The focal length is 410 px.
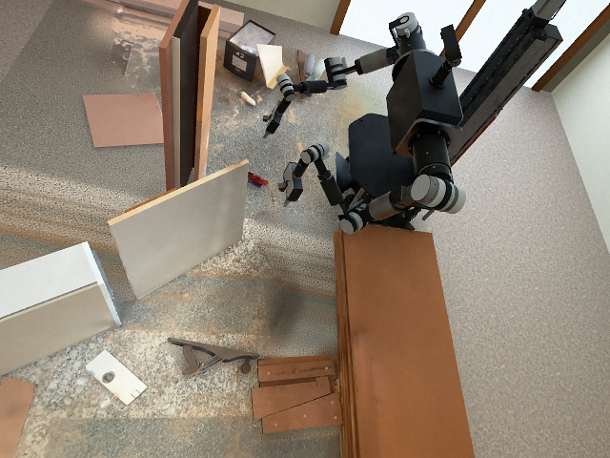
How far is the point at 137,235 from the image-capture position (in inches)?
52.48

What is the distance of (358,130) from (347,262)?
639 millimetres

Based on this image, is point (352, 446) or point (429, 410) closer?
point (352, 446)

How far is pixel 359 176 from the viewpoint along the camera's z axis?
181.3cm

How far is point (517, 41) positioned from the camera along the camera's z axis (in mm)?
1394

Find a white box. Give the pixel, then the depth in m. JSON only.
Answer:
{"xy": [39, 318], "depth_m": 1.181}

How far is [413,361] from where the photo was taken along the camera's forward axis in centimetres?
166.5

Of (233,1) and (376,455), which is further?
(233,1)

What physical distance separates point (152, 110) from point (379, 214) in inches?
51.04

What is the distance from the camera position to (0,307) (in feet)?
3.623

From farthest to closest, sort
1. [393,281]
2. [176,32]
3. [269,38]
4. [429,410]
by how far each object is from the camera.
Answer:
1. [269,38]
2. [393,281]
3. [429,410]
4. [176,32]

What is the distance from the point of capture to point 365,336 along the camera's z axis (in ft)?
5.460

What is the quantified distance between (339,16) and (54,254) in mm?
2289

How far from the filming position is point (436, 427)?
1.557m

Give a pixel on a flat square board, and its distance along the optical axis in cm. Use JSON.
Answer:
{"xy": [107, 130], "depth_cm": 195.0}

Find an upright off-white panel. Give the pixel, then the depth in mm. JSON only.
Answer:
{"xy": [193, 223], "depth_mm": 1501}

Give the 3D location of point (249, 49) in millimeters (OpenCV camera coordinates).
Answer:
(-309, -994, 2269)

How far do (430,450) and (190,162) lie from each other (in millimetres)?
1532

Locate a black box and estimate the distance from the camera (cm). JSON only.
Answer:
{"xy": [237, 52], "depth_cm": 223.4}

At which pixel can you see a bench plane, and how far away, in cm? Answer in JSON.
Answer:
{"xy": [214, 351], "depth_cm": 153.5}

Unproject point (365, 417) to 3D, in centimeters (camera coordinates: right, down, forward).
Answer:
(22.3, 69.3, 150.9)

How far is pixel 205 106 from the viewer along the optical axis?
1.460m
